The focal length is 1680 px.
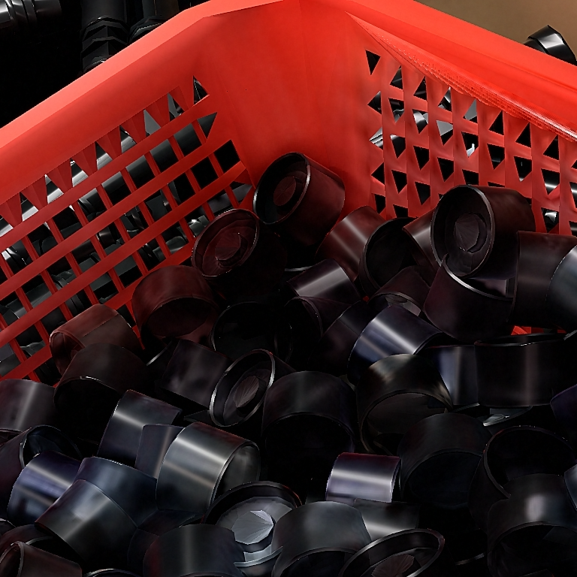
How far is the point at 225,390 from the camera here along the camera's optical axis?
0.467 metres

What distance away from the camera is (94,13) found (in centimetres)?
68.6

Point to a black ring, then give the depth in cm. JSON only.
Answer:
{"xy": [324, 409], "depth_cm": 42.7}

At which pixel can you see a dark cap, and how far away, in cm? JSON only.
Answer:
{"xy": [293, 181], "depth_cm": 51.1}

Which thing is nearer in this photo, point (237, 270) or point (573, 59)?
point (237, 270)

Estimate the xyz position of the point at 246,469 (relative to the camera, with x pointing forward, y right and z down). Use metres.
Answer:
(0.426, -0.011, 0.046)

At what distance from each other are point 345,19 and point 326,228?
0.208 feet

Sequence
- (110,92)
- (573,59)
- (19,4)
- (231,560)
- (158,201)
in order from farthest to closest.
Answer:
(19,4) > (158,201) > (573,59) > (110,92) > (231,560)

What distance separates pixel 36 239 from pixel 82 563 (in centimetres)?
19.0

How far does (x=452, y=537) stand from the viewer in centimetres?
41.7

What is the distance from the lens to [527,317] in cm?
43.6

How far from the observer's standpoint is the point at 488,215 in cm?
44.5

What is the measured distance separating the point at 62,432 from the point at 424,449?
11.7cm

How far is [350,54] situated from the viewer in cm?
50.0

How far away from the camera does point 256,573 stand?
37.9 centimetres

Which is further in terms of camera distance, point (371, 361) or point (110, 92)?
point (110, 92)

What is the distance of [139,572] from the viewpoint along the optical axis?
0.404 m

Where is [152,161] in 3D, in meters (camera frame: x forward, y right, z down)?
(0.504, -0.041, -0.038)

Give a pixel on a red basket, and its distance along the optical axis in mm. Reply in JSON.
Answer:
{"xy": [283, 70], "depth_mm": 513}

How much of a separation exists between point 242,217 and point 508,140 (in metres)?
0.094
